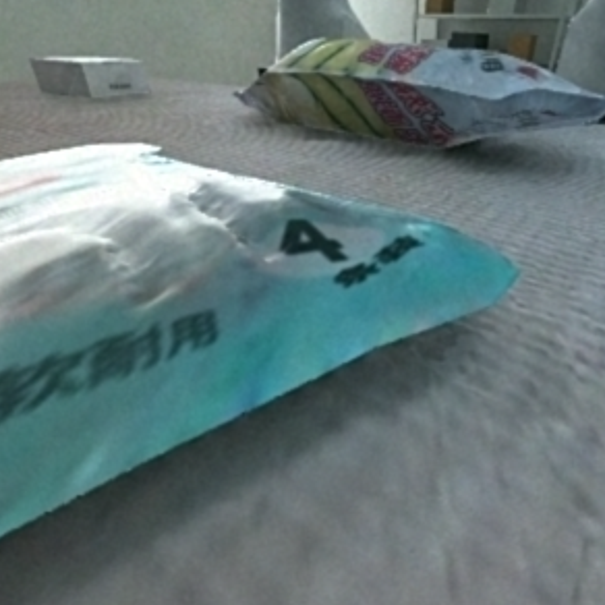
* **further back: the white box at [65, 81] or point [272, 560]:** The white box at [65, 81].
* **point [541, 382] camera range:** 8.7 cm.
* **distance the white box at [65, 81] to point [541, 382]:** 67.1 cm.
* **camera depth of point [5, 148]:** 33.4 cm.
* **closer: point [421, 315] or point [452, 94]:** Point [421, 315].
